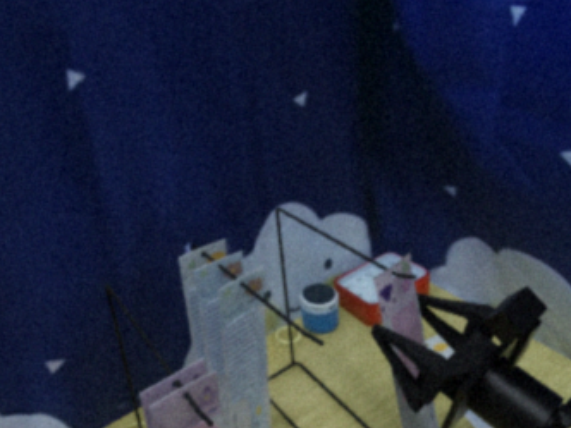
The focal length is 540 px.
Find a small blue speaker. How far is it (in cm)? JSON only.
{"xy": [325, 318], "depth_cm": 83.7}
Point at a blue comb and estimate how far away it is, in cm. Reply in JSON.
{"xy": [245, 399], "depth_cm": 58.8}
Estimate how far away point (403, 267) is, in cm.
53.3
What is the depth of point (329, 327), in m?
0.845
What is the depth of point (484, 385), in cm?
45.8
